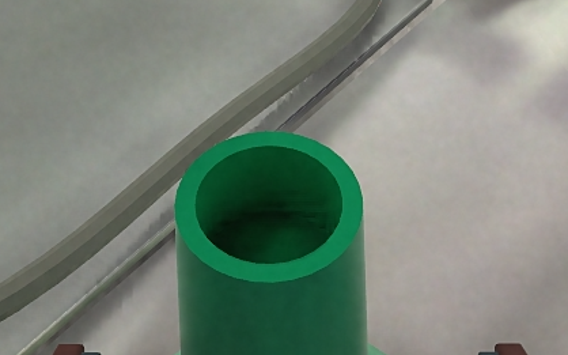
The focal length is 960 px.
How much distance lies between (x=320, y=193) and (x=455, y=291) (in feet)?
0.340

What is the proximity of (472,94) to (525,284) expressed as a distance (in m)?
0.060

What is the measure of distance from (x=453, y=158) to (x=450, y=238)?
0.082 feet

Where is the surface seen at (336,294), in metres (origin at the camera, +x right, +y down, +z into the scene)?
(0.006, 0.014, 0.117)

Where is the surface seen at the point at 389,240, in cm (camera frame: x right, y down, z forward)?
(2.5, 1.5, 22.9)

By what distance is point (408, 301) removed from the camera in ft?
0.719

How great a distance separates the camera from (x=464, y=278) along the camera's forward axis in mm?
223

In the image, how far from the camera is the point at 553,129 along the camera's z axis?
9.88 inches

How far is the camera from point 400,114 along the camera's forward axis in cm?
25.4

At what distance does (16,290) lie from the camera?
195 mm

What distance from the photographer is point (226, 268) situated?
0.363 ft

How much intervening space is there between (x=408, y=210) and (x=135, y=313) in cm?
7.0

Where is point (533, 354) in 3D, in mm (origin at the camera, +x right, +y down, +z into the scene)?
(54, 38, 211)

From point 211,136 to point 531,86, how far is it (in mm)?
92

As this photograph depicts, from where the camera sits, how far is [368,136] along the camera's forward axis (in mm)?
250

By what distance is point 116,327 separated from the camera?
0.706 ft

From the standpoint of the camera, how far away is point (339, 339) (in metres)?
0.125
